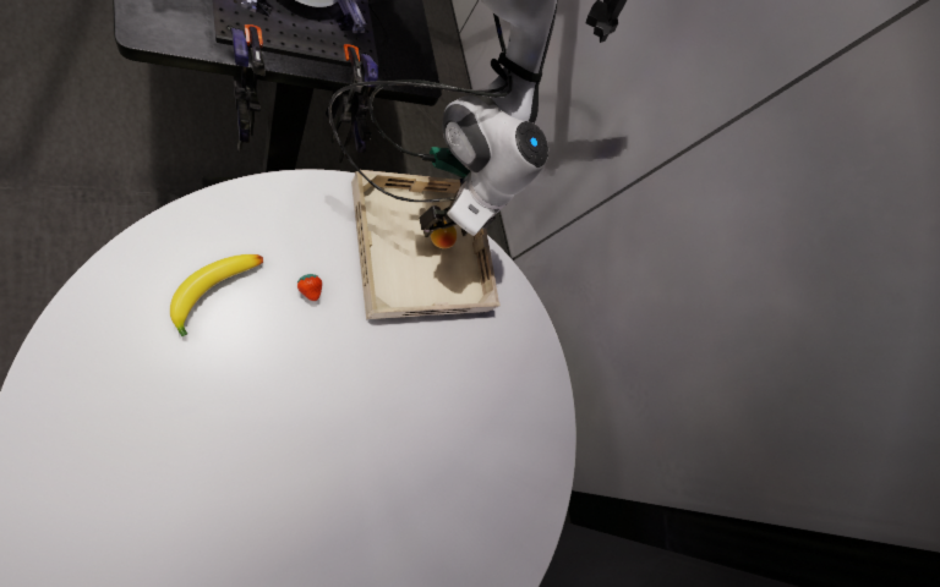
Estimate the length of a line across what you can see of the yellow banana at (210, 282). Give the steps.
Actual size: about 15.1 cm
Endpoints: (171, 320), (241, 254)
Size in the image = sqrt((241 - 171)^2 + (320 - 254)^2) = 96 px
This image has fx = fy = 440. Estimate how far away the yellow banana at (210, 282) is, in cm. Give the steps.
Depth = focal length * actual size / size in the image = 440 * 15.1 / 96 = 69.2 cm
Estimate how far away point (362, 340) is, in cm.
85.6
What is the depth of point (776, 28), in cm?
100.8
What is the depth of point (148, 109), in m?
1.49
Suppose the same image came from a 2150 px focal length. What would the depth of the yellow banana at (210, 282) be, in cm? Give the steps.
Depth = focal length * actual size / size in the image = 2150 * 15.1 / 96 = 338.2 cm
